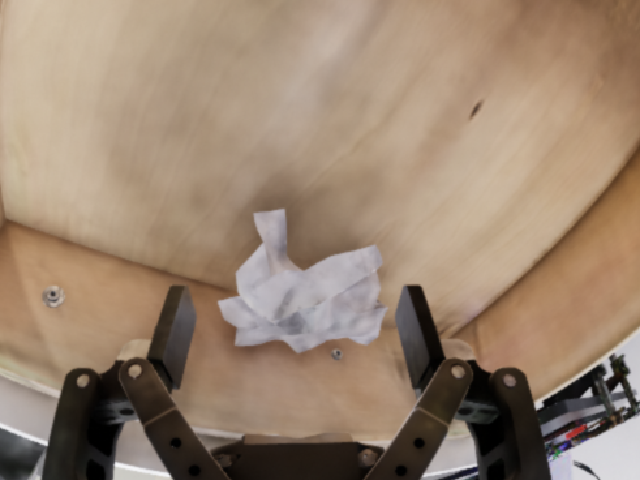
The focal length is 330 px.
When you look at this photo, can you tell me which of the two, the point at (189, 265) or the crumpled paper seen at (300, 301), is positioned farther away from the camera that took it?
the point at (189, 265)

Estimate the camera's range to the point at (527, 111). Give it in cm.
approximately 12.9 cm

Compute the depth of the point at (71, 142) in camera coordinates. Give it in cm.
approximately 11.6 cm

How far does the point at (132, 111) lie from the point of view of this shot in cm?
approximately 11.3 cm

Need depth of the point at (464, 408) from the camera. Give it in cm.
approximately 9.5 cm

The point at (164, 471) is how far from the camera in cm?
approximately 11.3 cm

